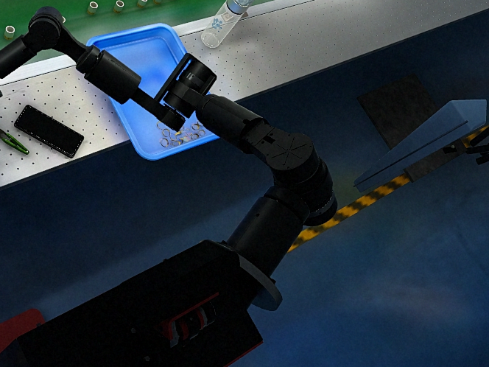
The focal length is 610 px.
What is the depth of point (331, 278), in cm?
255.3
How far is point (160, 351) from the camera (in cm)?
80.4
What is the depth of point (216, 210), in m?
2.480
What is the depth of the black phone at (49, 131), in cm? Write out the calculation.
True span: about 16.5 cm
Opposite edges: (20, 114), (78, 148)
Span in the image = sqrt((78 - 20)^2 + (148 - 114)^2) = 67 px
Distance from the camera = focal length * true span / span in the image = 610 * 16.5 / 67 = 150.2 cm
